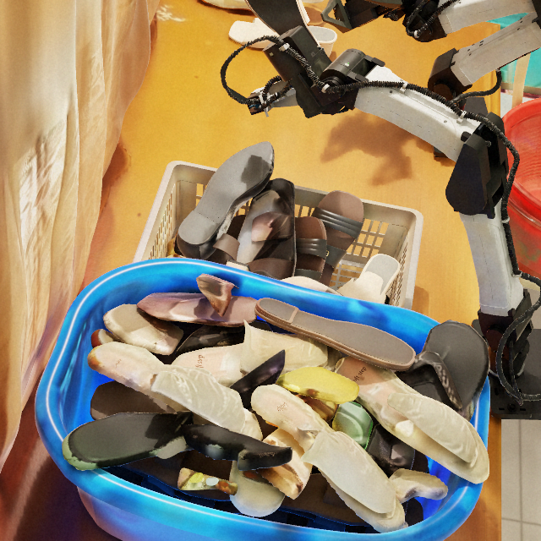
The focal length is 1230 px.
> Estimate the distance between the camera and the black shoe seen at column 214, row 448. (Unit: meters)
around 1.60m
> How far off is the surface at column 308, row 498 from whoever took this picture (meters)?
around 1.65m
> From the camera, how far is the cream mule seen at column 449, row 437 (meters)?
around 1.63m
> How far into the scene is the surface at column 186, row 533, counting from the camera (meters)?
around 1.65m
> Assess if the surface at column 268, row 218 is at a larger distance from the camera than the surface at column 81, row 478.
yes
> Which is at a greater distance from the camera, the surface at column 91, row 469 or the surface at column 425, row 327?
the surface at column 425, row 327
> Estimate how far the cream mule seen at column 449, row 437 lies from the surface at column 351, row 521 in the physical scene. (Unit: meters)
around 0.17m
